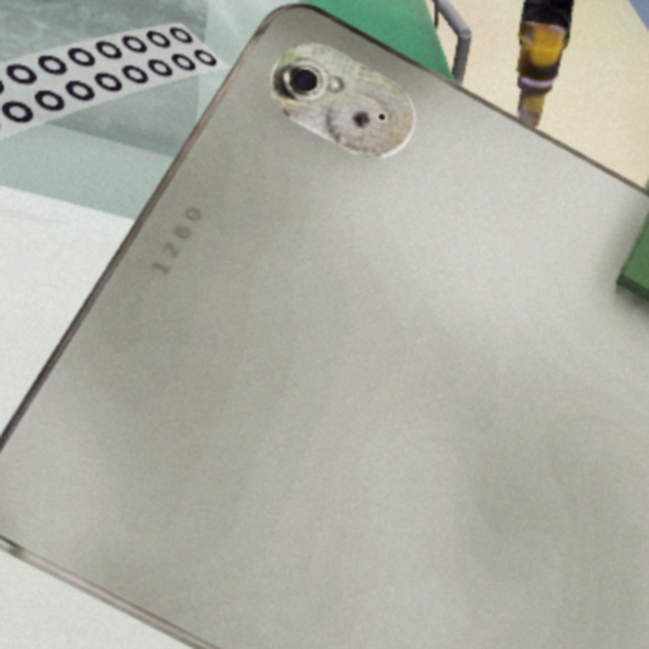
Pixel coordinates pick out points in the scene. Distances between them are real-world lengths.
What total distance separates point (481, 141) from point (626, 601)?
0.329ft

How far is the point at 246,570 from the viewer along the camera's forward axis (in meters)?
0.174

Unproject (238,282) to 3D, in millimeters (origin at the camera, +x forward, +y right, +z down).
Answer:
(191, -17, -8)

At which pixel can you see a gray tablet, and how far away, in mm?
(624, 564), 178 mm

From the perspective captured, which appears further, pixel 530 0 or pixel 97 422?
pixel 530 0

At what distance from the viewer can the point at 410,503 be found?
180mm

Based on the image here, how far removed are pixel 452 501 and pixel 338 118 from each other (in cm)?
8.2

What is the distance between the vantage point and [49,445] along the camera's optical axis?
17.9cm

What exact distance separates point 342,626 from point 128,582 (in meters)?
0.040

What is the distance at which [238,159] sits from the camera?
199 mm

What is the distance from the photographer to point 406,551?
0.177 metres

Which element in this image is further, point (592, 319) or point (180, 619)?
point (592, 319)

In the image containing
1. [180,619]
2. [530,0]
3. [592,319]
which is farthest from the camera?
[530,0]

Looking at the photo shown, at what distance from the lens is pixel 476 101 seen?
20.6 cm

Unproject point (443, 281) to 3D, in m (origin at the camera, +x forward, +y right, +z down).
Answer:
(0.194, 0.025, -0.009)

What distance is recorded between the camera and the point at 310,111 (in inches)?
7.94

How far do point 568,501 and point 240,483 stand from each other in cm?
6.5

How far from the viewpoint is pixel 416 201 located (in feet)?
0.651
